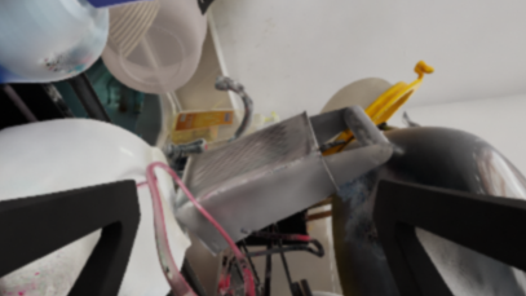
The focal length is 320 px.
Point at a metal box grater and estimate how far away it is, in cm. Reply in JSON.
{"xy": [279, 176], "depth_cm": 23.1}
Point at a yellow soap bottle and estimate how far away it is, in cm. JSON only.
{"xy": [202, 120], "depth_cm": 77.8}
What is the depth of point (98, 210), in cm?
7.5
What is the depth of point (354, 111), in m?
0.264
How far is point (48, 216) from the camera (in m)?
0.057
